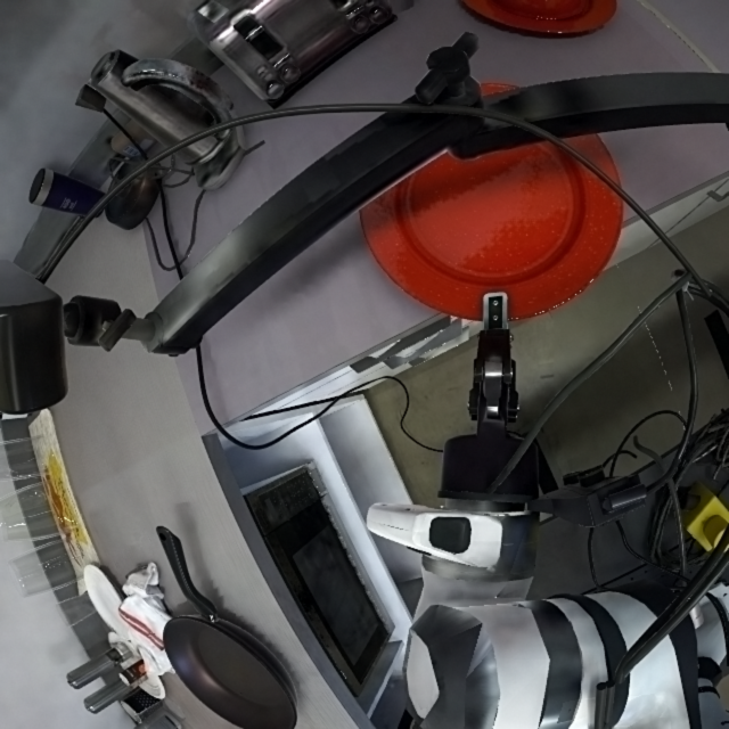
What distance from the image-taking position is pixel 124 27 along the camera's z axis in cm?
36.9

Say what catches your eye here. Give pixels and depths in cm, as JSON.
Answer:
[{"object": "steel kettle", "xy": [196, 107], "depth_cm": 42.5}, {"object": "black frying pan", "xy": [228, 686], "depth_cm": 55.0}]

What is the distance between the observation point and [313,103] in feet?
1.559

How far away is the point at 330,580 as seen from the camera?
73.9 centimetres

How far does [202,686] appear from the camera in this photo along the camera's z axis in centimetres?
54.4

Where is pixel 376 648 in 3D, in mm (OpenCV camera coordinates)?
(29, 686, 733)

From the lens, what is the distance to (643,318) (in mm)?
148

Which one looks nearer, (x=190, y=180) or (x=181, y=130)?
(x=181, y=130)

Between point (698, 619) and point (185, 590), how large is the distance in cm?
77.3

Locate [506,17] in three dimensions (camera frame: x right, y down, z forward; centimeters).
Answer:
(20.4, -50.0, 35.2)

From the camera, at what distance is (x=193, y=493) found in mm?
553

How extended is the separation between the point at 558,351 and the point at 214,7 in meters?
1.309

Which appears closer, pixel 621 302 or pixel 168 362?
pixel 168 362

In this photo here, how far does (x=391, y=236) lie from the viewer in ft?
1.160

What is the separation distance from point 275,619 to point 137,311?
584 millimetres

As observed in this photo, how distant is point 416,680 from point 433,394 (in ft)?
3.943

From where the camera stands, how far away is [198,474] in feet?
1.793

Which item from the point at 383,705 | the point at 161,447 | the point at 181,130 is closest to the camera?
the point at 181,130
